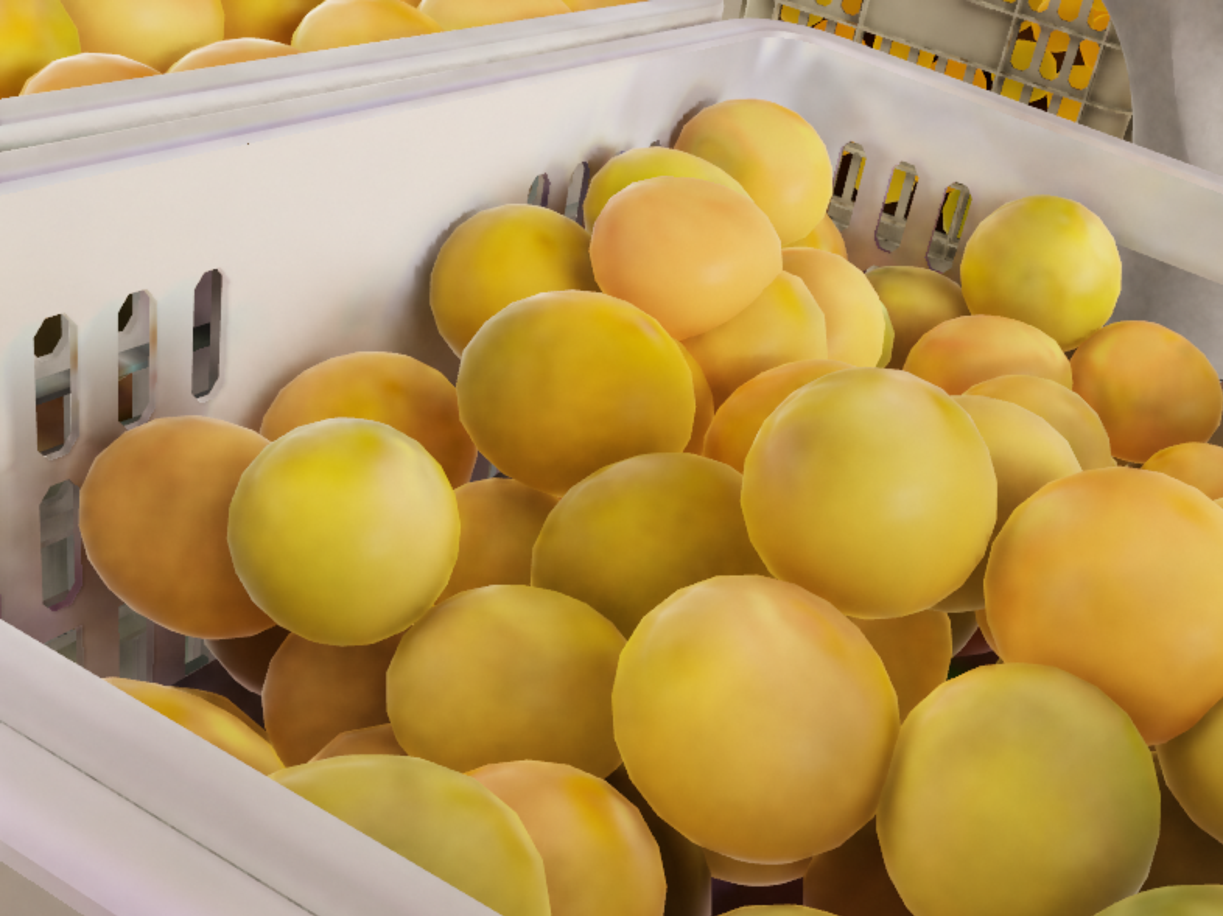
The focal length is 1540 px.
1. need width of the fruit near x=728, y=725
In inches, please.
About 2.2 inches
2. depth from camera for the fruit near x=728, y=725
In inches, please.
About 11.2 inches
